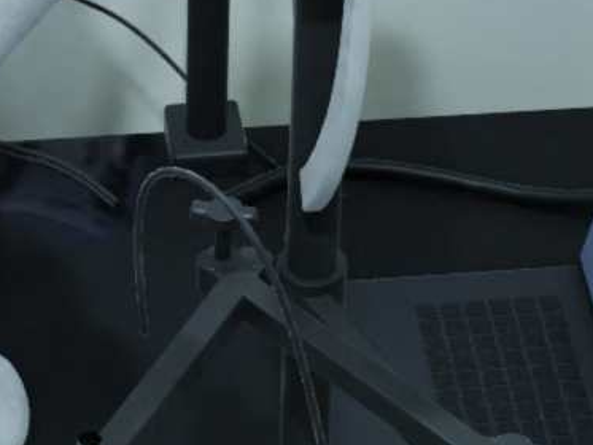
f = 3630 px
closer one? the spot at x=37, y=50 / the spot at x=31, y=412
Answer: spot at x=31, y=412
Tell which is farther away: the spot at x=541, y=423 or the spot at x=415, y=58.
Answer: spot at x=415, y=58
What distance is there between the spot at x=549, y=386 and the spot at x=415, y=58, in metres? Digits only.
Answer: 0.5
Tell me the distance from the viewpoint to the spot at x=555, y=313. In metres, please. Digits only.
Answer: 2.7
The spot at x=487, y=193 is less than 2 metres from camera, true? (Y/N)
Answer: N
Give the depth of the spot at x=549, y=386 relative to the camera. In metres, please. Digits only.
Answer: 2.7
